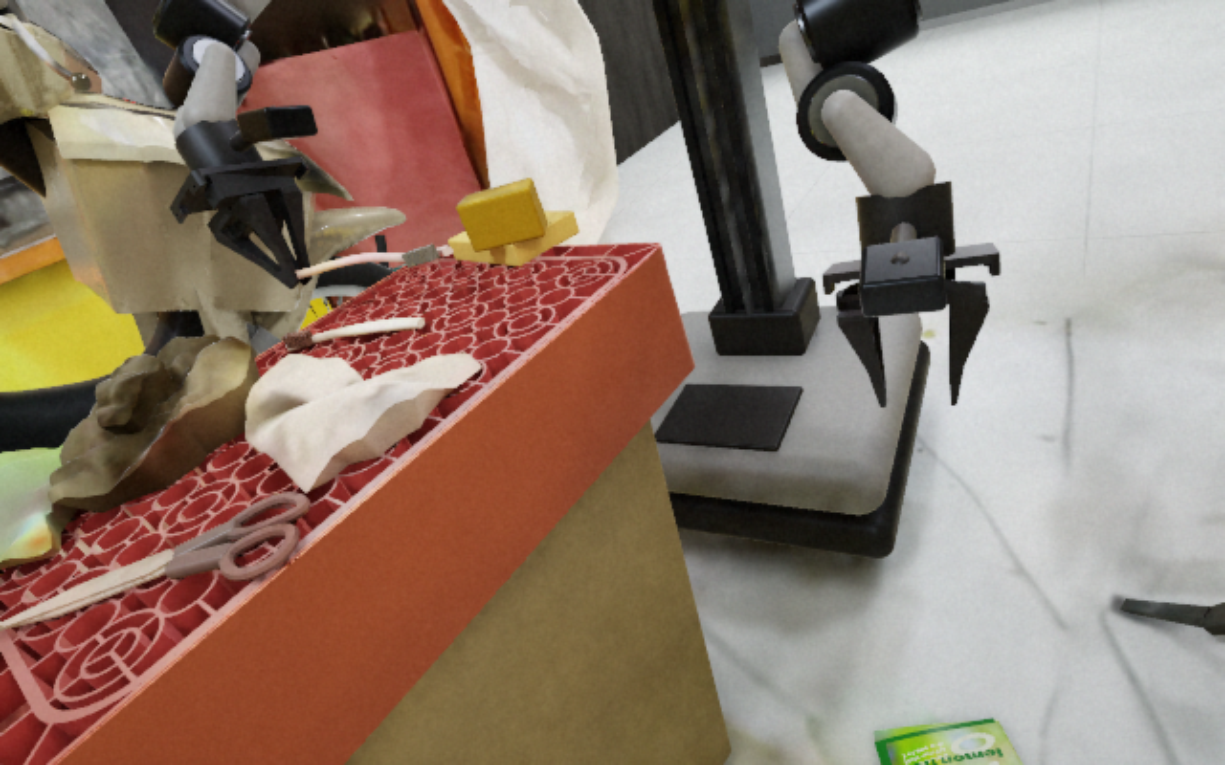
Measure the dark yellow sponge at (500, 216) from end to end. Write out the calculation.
Real size ≈ 6.9 cm
Opposite edges: (463, 227), (541, 205)
Size in pixels = √((541 - 463)² + (227 - 205)²) = 81 px
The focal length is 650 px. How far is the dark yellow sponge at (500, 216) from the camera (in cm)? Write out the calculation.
Depth = focal length · real size / size in pixels = 650 · 6.9 / 81 = 55.4 cm
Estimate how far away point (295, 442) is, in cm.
37.2
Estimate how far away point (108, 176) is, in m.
0.85
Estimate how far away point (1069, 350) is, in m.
1.21
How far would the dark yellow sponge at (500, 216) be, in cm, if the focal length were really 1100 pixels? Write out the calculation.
Depth = focal length · real size / size in pixels = 1100 · 6.9 / 81 = 93.7 cm
